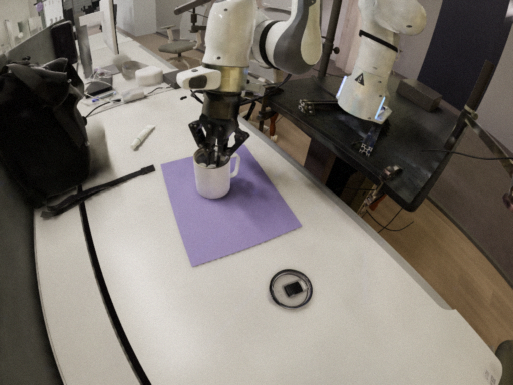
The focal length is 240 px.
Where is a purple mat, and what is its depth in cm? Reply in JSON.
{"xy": [228, 220], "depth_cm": 53.6}
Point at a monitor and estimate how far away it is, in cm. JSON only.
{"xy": [81, 22], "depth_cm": 87.0}
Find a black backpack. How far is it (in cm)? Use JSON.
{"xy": [27, 128], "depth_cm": 37.0}
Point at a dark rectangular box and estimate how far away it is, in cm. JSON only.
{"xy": [421, 99], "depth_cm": 95.1}
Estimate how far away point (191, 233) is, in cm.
50.3
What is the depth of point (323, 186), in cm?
65.0
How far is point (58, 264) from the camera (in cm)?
39.9
